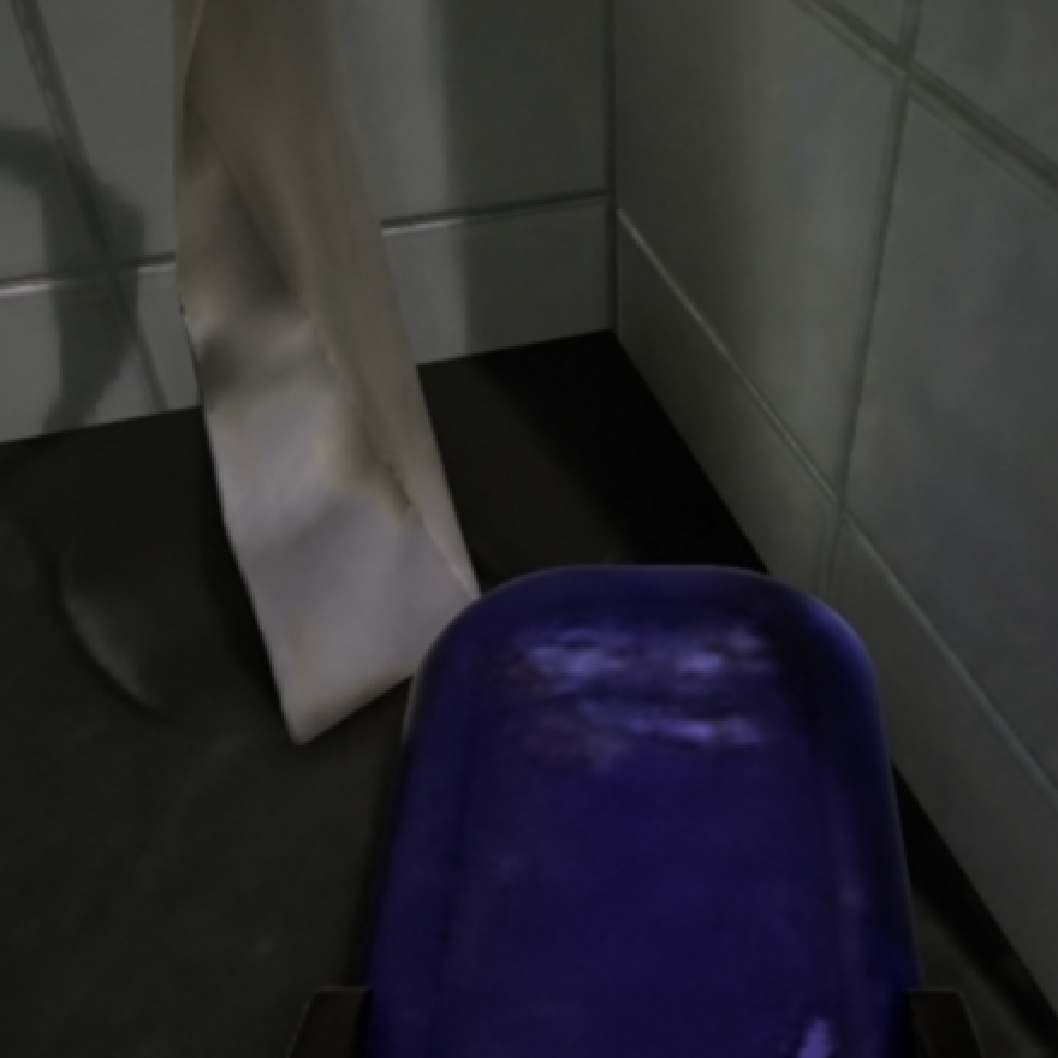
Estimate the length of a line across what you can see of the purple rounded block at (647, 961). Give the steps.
Actual span ≈ 6.6 cm
Edges: (358, 961), (920, 961)
Apparent span = 920 - 358 = 562 px
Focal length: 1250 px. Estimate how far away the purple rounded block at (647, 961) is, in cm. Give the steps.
Depth = focal length × actual span / apparent span = 1250 × 6.6 / 562 = 14.7 cm
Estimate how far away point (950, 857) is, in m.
0.21
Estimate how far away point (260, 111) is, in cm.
16.7
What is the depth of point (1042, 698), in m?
0.17
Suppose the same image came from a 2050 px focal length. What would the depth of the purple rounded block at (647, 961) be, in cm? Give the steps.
Depth = focal length × actual span / apparent span = 2050 × 6.6 / 562 = 24.1 cm
